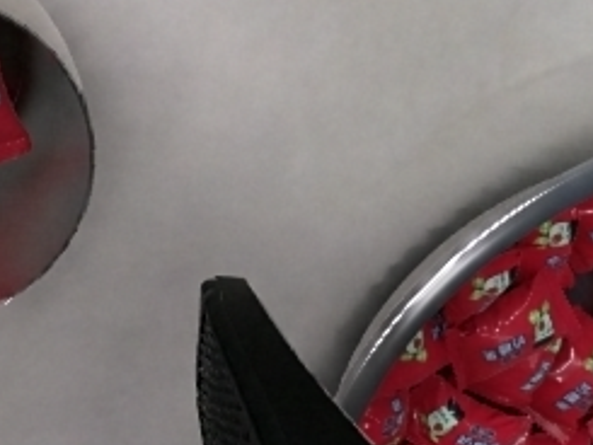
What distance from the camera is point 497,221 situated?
0.25 metres

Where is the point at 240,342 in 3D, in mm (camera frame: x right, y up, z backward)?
(-8, -15, -109)

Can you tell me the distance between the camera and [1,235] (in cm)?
17.5

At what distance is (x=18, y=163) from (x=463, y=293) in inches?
5.41

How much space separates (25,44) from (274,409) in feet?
0.46

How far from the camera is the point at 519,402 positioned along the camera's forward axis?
1.050 feet

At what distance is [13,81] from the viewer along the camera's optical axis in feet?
0.67

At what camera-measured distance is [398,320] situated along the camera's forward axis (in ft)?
0.81

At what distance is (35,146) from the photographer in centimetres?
19.5

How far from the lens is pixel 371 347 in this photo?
24.9 cm

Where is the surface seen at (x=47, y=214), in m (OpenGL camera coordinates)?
(-0.053, 0.002, -0.169)

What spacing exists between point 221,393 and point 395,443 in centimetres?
20.5

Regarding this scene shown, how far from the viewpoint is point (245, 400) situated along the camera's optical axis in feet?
0.33

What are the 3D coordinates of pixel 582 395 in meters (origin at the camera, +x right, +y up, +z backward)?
(0.091, -0.057, -0.319)

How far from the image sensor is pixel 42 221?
0.17m
